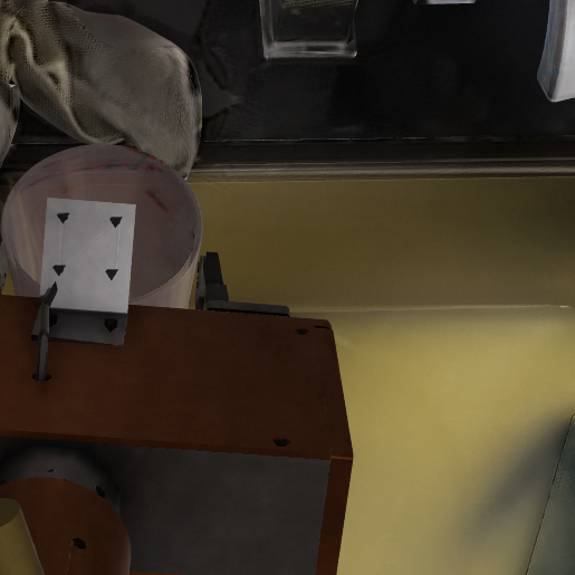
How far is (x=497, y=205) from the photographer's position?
645 mm

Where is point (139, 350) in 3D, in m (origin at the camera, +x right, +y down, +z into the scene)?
(-0.044, 0.018, 0.399)

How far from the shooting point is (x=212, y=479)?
35.8cm

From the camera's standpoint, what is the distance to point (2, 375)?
0.376 meters

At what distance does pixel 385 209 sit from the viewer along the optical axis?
640 millimetres

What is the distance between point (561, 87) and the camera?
33.0cm

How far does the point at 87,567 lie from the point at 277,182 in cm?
32.7

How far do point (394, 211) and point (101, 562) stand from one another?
0.356 m

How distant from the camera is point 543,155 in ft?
2.018

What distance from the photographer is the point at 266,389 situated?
38.5 cm

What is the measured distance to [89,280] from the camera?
1.353 ft

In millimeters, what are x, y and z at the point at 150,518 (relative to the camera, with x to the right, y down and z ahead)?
(-37, 62, 363)

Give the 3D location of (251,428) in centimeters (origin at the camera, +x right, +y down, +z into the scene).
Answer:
(-1.0, 3.8, 36.4)

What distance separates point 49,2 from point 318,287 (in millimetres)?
217

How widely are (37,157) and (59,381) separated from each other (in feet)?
0.750

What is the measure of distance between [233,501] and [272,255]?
31.8 cm

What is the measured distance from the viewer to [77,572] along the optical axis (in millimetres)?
303
